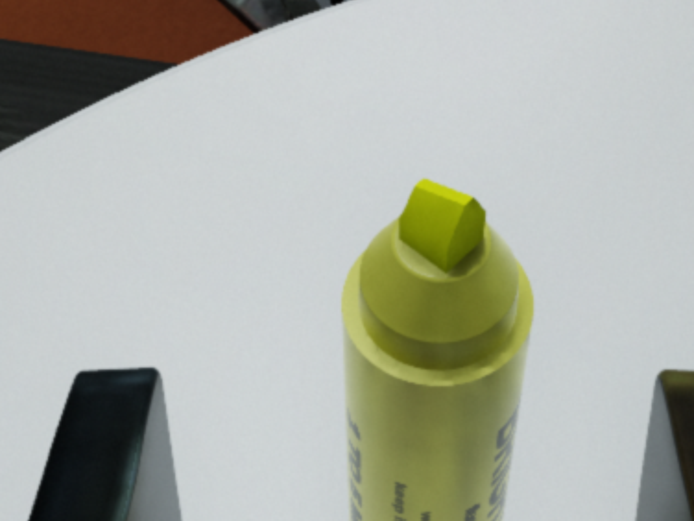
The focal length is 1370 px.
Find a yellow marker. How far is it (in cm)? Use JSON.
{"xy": [438, 315], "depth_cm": 10.5}
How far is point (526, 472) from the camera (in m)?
0.208
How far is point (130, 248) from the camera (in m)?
0.230
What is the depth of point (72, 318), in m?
0.222
